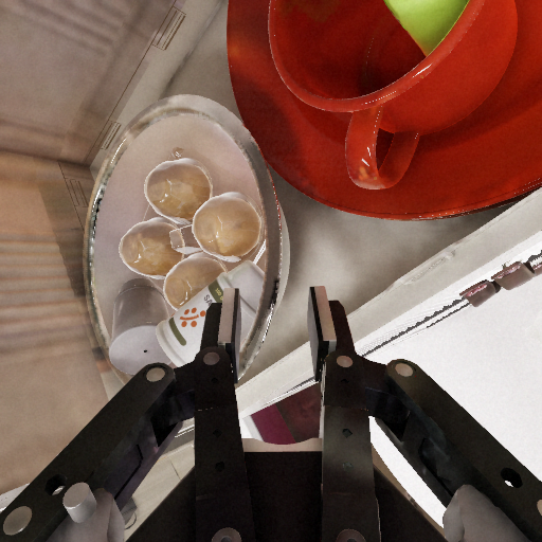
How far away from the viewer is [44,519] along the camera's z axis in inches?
3.41

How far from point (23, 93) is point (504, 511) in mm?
389

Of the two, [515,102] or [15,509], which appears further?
[515,102]

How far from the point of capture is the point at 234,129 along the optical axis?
0.678ft

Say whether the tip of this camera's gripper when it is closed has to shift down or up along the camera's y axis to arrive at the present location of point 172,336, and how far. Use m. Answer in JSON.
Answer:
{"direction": "down", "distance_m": 0.023}

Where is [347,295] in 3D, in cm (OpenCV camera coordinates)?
(4.9, 1.6, 24.9)

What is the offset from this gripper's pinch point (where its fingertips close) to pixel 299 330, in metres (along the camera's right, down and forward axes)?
(0.018, 0.029, 0.102)

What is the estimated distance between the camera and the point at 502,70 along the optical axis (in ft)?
0.567

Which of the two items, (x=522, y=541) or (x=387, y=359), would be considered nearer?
(x=522, y=541)

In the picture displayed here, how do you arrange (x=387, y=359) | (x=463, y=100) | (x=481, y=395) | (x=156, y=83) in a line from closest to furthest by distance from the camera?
(x=463, y=100)
(x=156, y=83)
(x=481, y=395)
(x=387, y=359)

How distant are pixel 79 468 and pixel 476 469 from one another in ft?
0.324

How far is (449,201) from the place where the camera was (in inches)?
7.25

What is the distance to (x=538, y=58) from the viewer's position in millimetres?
176

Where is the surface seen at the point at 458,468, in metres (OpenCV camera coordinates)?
(0.050, 0.052, 0.102)

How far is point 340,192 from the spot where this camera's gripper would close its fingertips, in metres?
0.085

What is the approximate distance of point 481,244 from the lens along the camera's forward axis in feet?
0.542

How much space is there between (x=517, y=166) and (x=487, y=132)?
23 millimetres

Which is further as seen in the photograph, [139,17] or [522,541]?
[139,17]

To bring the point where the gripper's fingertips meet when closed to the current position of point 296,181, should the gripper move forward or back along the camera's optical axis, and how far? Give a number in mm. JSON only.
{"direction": "forward", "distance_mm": 66}

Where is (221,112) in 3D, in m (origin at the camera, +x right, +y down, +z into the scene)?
(-0.027, -0.087, 0.213)

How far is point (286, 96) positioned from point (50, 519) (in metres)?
0.240

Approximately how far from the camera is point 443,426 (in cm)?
10.6

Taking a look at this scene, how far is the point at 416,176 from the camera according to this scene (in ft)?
0.647

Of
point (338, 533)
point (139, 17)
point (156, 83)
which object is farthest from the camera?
point (156, 83)

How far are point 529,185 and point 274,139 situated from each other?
0.477ft

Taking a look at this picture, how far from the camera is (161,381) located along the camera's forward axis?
12.0cm

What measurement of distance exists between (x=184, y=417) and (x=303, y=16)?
17.8 cm
